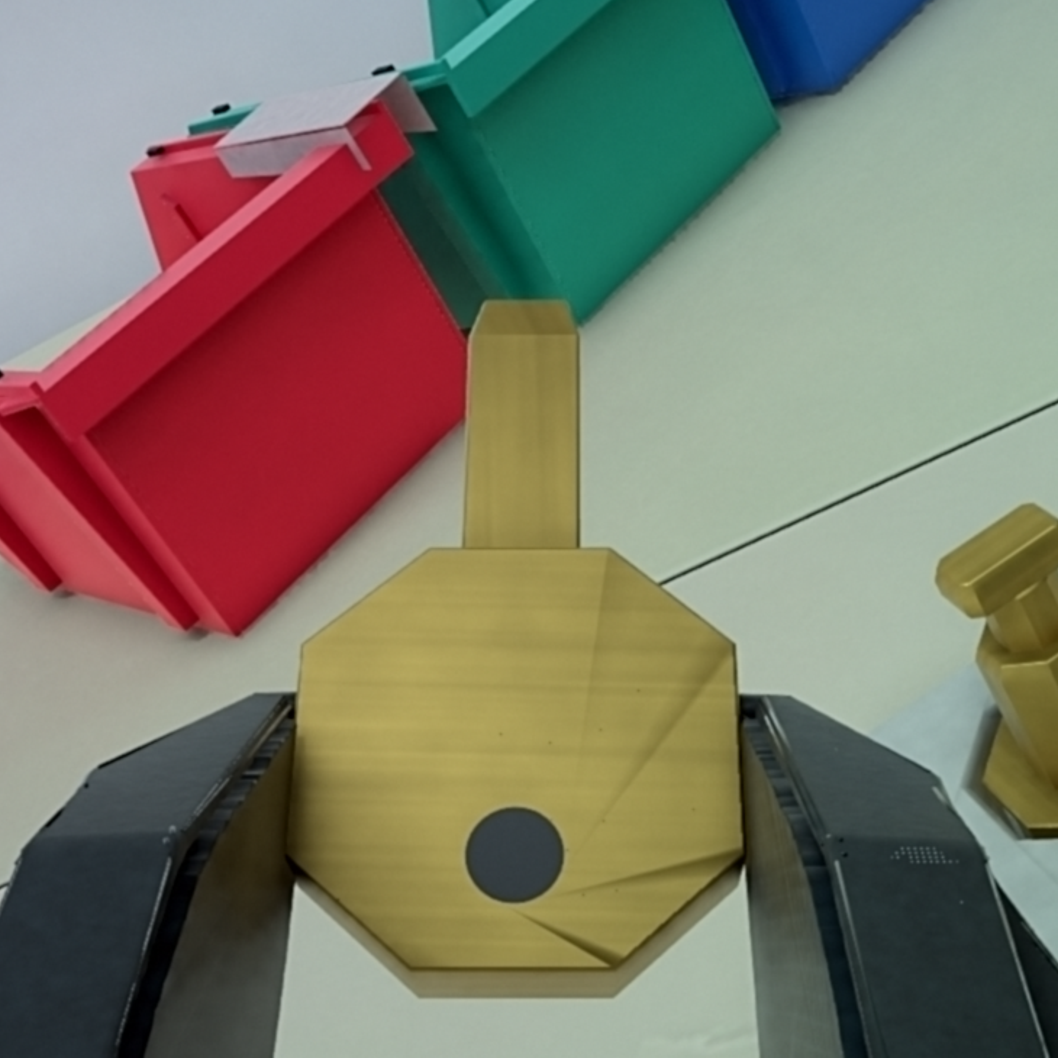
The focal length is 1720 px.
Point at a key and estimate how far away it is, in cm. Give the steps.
Position in the image: (574, 819)
Edges: (300, 649), (735, 649)
Span in the image = 735 - 300 = 435 px
Real span: about 2.8 cm
Distance from the camera = focal length * real span / span in the image = 1720 * 2.8 / 435 = 11.1 cm
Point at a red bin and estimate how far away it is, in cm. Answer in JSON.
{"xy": [135, 484], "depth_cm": 37.9}
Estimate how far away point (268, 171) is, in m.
0.426
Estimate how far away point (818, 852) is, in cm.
8.4
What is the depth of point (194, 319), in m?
0.371
